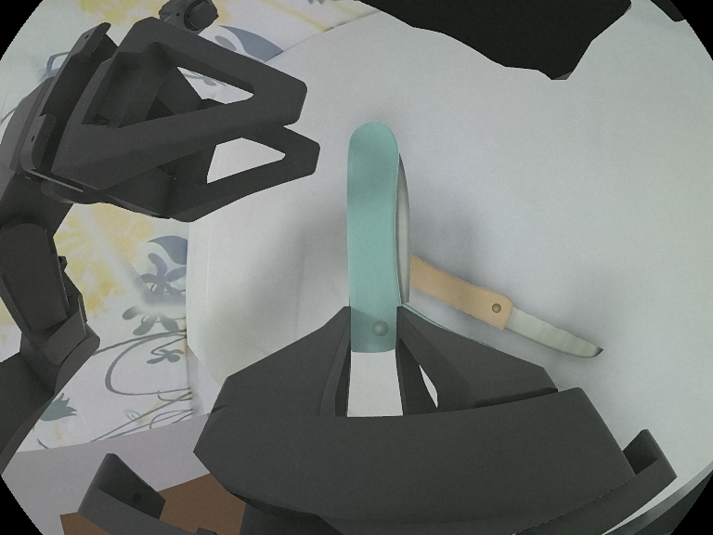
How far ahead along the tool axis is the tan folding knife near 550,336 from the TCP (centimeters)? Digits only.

2.1

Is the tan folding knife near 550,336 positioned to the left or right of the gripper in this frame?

right

